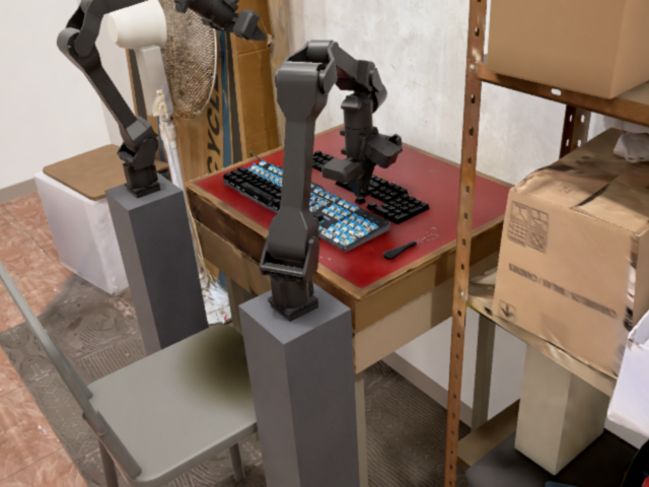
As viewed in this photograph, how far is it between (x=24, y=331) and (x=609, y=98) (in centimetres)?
227.2

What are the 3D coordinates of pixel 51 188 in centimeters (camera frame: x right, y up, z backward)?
(-106.6, 21.6, -262.2)

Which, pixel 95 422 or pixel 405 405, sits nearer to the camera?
pixel 95 422

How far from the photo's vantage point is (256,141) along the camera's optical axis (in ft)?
6.89

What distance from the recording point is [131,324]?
2.51 meters

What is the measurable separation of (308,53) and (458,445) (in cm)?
90.1

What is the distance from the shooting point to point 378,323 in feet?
4.22

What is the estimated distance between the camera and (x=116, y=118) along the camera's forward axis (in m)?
1.50

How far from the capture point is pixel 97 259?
2.61 m

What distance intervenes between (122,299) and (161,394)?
4.216ft

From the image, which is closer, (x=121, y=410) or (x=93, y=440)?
(x=121, y=410)

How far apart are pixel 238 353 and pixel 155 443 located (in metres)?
0.29

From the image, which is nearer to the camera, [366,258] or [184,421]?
[366,258]

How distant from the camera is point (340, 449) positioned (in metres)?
1.30

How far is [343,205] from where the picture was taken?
1439mm

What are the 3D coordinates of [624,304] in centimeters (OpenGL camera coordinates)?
(42.7, -8.7, -98.8)

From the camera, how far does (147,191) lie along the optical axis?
1.58 metres
